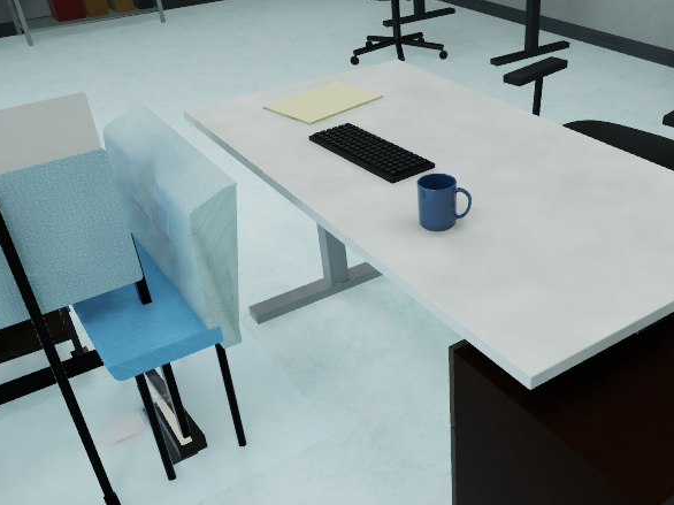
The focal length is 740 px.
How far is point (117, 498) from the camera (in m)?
1.839
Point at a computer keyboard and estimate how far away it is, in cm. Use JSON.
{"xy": [341, 142], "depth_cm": 184.9}
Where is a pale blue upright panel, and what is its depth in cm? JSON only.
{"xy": [180, 183], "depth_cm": 160.6}
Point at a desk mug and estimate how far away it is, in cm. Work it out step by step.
Pixel: (433, 197)
Edges: (443, 173), (445, 231)
Apparent size = sqrt((445 - 443)**2 + (231 - 173)**2) = 58 px
Actual size ~ 11.9 cm
Depth = focal length * actual size / apparent size = 740 * 11.9 / 58 = 151.8 cm
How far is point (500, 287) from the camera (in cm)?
132.0
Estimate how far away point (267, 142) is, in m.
1.913
